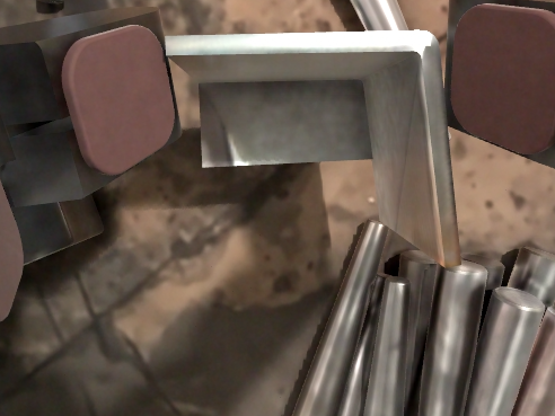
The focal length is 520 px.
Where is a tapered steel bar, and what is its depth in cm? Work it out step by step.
Position in the image: (507, 319)
Endpoints: (467, 399), (510, 413)
Apparent size = √((510 - 467)² + (413 - 399)²) = 45 px
Physical size ≈ 1.9 cm
Depth = focal length · physical size / apparent size = 520 · 1.9 / 45 = 22.0 cm
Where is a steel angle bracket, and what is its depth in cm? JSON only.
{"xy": [258, 114], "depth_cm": 19.8}
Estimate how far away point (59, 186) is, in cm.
10.9
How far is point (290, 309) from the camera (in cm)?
25.9
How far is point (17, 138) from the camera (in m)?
0.103
